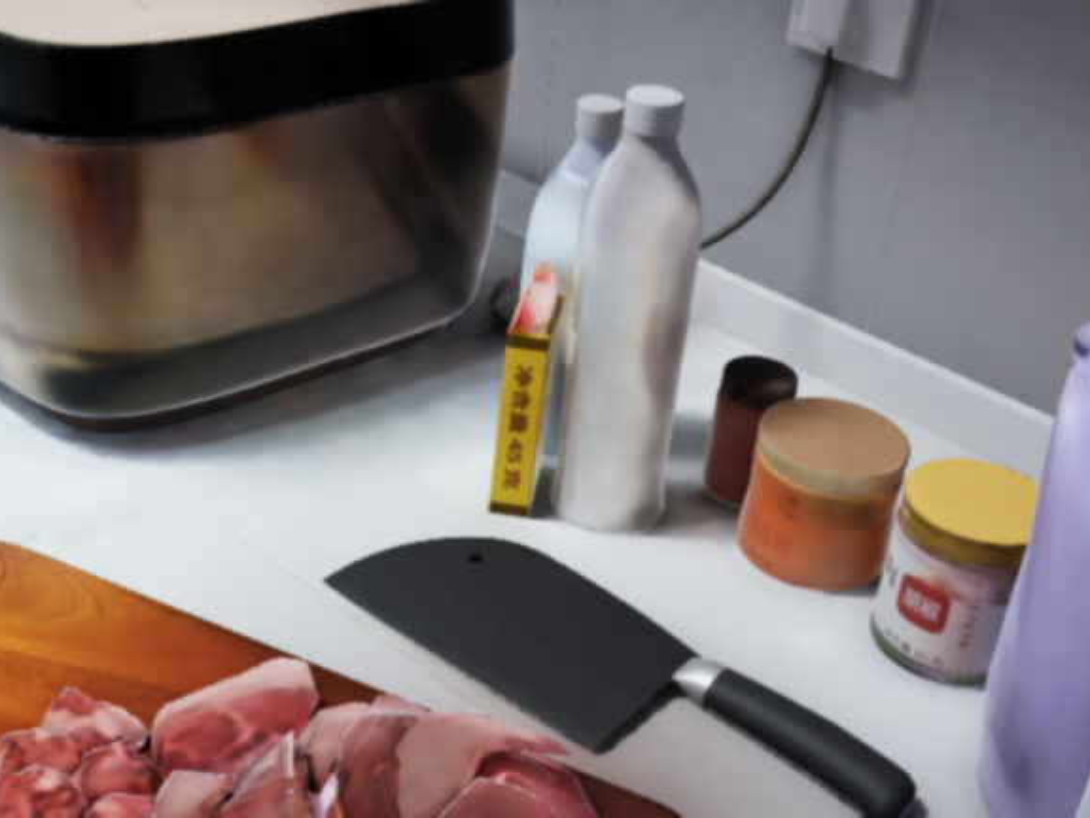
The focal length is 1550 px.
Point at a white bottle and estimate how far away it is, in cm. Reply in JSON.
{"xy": [610, 487], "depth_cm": 86.1}
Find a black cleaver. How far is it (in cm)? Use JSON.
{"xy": [500, 616], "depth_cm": 78.8}
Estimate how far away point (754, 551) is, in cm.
86.0
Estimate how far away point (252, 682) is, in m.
0.670
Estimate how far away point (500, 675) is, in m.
0.752
